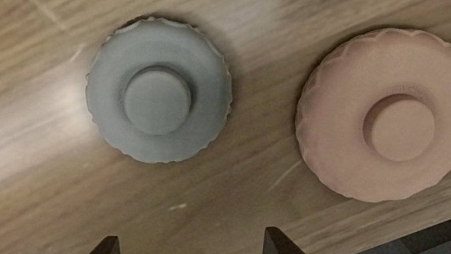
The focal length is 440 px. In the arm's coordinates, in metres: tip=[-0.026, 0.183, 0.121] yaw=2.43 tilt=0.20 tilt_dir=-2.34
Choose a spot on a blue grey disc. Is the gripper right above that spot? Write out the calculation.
Blue grey disc: at (151, 68)
Where the gripper would land: (189, 148)
Error right in the picture ≈ -0.015 m
Error up in the picture ≈ 0.034 m
Picture right, in the arm's axes = (cos(yaw), sin(yaw)) = (cos(2.43), sin(2.43)) = (-0.757, 0.653)
Picture up, in the arm's axes = (-sin(yaw), cos(yaw)) = (-0.653, -0.757)
Move = error right · picture right + error up · picture up = -0.015 · (-0.757, 0.653) + 0.034 · (-0.653, -0.757) = (-0.011, -0.036) m
Goal = tip + move = (-0.026, 0.183) + (-0.011, -0.036) = (-0.037, 0.147) m
Distance to move = √((-0.011)² + (-0.036)²) = 0.038 m
Lined up (within 0.02 m)? 0.038 ≥ 0.02, so no
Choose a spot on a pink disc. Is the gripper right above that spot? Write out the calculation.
Pink disc: at (382, 127)
Where the gripper would land: (189, 148)
Error right in the picture ≈ 0.076 m
Error up in the picture ≈ 0.011 m
Picture right, in the arm's axes = (cos(yaw), sin(yaw)) = (cos(2.43), sin(2.43)) = (-0.757, 0.653)
Picture up, in the arm's axes = (-sin(yaw), cos(yaw)) = (-0.653, -0.757)
Move = error right · picture right + error up · picture up = 0.076 · (-0.757, 0.653) + 0.011 · (-0.653, -0.757) = (-0.065, 0.041) m
Goal = tip + move = (-0.026, 0.183) + (-0.065, 0.041) = (-0.091, 0.224) m
Distance to move = √((-0.065)² + 0.041²) = 0.077 m
Lined up (within 0.02 m)? 0.077 ≥ 0.02, so no
